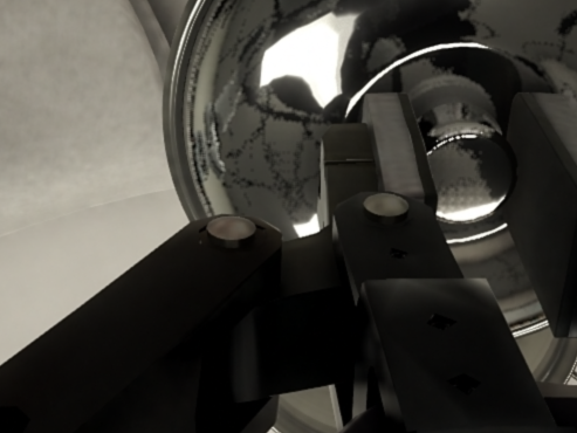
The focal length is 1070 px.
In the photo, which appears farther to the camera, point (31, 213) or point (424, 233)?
point (31, 213)

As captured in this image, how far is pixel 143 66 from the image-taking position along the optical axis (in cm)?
25.6

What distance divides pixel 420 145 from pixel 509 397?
63mm

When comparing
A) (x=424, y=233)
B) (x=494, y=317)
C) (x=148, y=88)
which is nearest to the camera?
(x=494, y=317)

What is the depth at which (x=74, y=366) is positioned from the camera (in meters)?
0.099

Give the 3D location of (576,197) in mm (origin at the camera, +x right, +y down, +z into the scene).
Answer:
(36, -2, 137)

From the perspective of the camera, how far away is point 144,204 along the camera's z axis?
0.319 meters

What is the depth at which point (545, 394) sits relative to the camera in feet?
0.327

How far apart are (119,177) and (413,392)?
0.587 feet

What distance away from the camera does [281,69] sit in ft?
0.552

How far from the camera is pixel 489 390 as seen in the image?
0.292 feet

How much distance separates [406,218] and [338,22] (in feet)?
0.162

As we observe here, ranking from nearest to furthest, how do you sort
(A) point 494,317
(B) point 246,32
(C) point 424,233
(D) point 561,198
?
(A) point 494,317
(C) point 424,233
(D) point 561,198
(B) point 246,32

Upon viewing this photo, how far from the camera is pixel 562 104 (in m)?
0.161

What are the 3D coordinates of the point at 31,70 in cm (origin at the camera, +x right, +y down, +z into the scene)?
(-6.2, -3.5, 25.8)

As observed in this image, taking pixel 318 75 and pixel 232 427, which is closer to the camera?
pixel 232 427

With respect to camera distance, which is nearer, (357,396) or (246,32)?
(357,396)

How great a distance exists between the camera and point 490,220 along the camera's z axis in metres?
0.179

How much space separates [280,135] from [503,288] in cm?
4.9

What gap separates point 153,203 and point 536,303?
15.3cm

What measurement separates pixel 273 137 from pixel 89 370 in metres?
0.081

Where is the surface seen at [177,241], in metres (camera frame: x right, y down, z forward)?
(-0.012, 0.003, 0.120)

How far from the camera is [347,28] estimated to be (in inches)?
6.48
